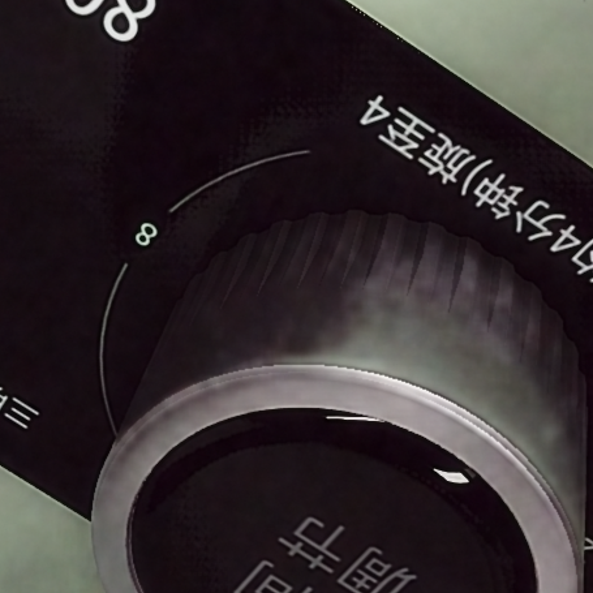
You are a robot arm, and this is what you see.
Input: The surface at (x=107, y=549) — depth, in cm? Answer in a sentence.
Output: It's 8.7cm away.
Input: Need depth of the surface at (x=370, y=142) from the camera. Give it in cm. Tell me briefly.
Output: Depth: 9.1cm.
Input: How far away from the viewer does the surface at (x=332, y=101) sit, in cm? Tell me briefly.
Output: Depth: 9.0cm.
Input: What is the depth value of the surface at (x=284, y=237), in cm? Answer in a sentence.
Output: I'd estimate 9.3cm.
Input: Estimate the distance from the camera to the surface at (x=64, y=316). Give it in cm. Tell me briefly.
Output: Maybe 10.3cm.
